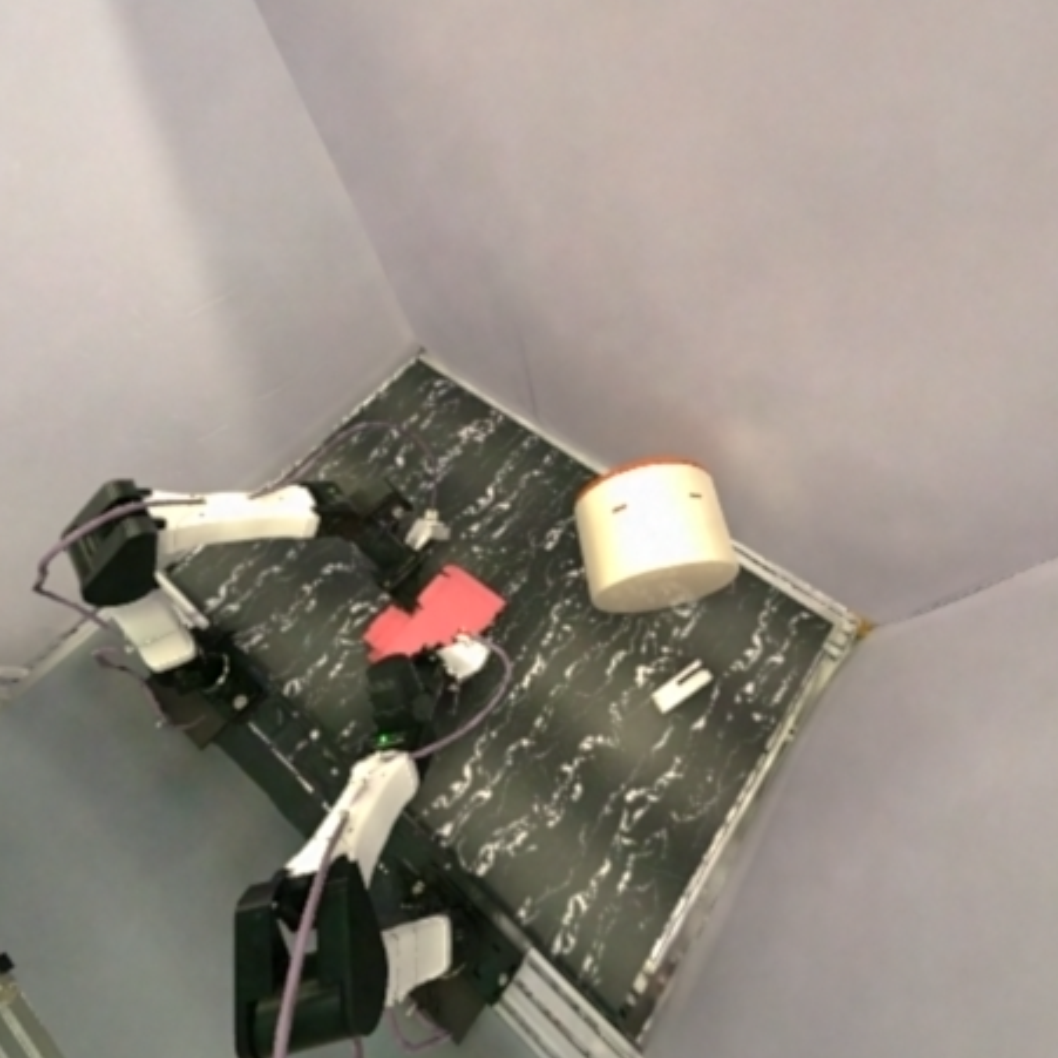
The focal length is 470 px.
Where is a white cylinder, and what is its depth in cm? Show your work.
Pixel: (625, 521)
Endpoints: (581, 552), (722, 517)
Span in pixels = sqrt((722 - 581)^2 + (552 - 517)^2) = 145 px
Real span: about 22.8 cm
Depth = focal length * real span / span in pixels = 470 * 22.8 / 145 = 73.9 cm
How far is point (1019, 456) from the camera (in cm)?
47.4
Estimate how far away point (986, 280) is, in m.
0.384
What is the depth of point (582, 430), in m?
0.966
